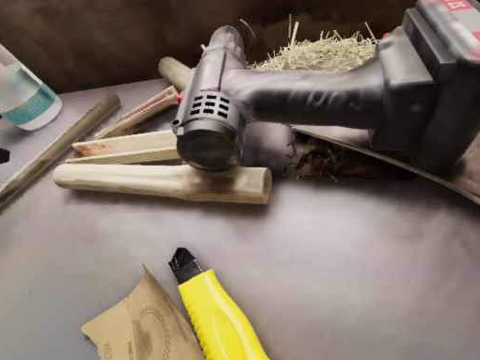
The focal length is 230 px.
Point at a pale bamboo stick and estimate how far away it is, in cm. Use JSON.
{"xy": [248, 180], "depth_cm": 19.2}
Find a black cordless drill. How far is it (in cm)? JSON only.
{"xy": [470, 69], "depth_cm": 11.3}
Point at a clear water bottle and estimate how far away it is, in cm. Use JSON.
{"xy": [8, 81], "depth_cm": 36.0}
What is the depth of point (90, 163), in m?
0.29
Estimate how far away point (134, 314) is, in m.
0.18
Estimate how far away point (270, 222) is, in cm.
19.9
